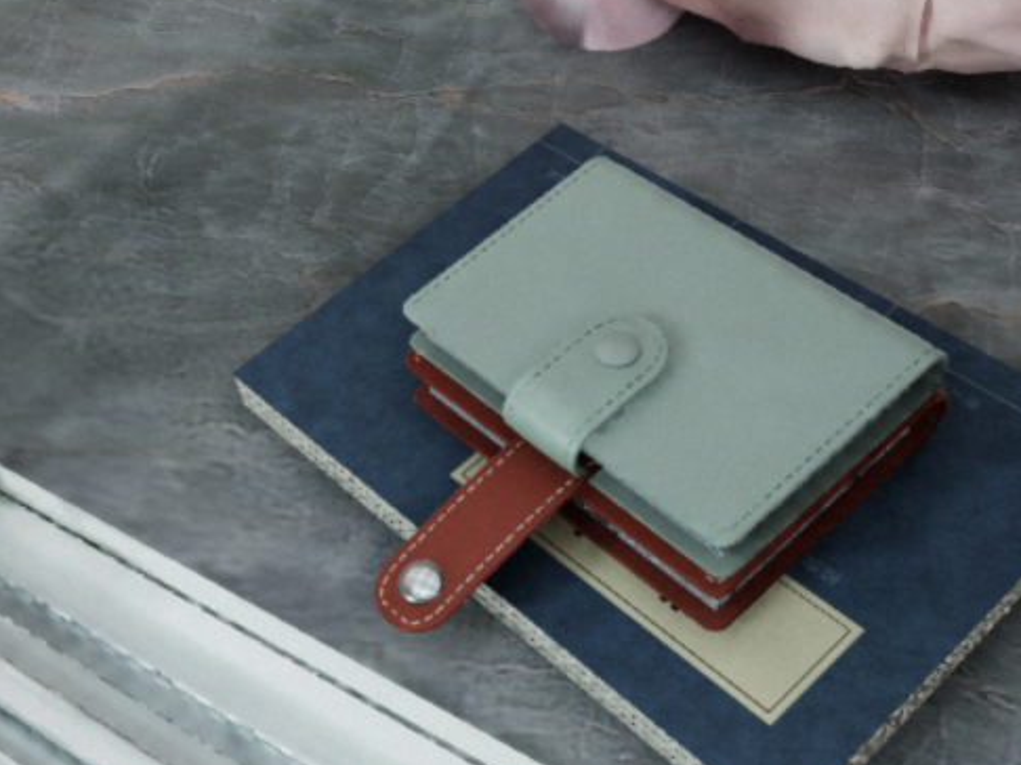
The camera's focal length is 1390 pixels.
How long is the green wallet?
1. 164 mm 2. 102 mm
2
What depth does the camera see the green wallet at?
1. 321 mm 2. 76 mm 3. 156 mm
1
